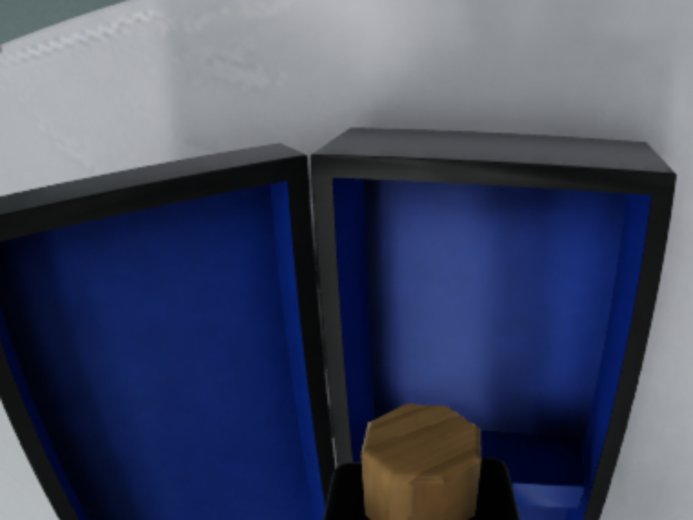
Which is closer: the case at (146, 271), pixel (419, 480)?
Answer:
pixel (419, 480)
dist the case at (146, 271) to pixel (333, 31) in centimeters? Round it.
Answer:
6
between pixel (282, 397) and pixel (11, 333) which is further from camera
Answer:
pixel (282, 397)
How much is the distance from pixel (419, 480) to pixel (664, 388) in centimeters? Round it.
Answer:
10
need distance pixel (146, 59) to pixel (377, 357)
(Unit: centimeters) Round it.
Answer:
9
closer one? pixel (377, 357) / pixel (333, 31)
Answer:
pixel (333, 31)
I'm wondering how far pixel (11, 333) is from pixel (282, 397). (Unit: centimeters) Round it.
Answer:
6
